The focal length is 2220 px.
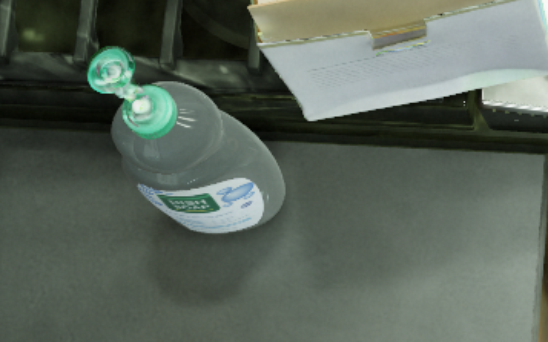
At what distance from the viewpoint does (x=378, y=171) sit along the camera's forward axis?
4.868 ft

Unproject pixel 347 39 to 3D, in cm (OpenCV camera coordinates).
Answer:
(4.1, -7.4, 124.7)

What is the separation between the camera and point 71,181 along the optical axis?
60.03 inches

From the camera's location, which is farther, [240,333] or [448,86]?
[240,333]

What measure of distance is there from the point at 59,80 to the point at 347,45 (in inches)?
10.30

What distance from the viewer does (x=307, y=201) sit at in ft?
4.88

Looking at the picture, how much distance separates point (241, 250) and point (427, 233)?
125 mm

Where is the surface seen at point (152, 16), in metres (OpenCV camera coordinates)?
(-0.083, -0.106, 1.512)

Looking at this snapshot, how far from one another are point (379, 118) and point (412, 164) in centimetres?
5.1

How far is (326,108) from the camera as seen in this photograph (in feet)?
4.51

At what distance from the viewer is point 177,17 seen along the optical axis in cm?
143.0

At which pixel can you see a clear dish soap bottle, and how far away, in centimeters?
(223, 172), 136.1 centimeters

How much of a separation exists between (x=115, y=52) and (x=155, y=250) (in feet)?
0.81

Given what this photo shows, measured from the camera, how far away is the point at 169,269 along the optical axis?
149.4 centimetres

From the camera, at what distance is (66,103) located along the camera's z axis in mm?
1486

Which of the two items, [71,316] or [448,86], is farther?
[71,316]

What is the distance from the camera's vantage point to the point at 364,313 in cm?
146.0

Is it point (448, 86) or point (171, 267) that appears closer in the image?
point (448, 86)
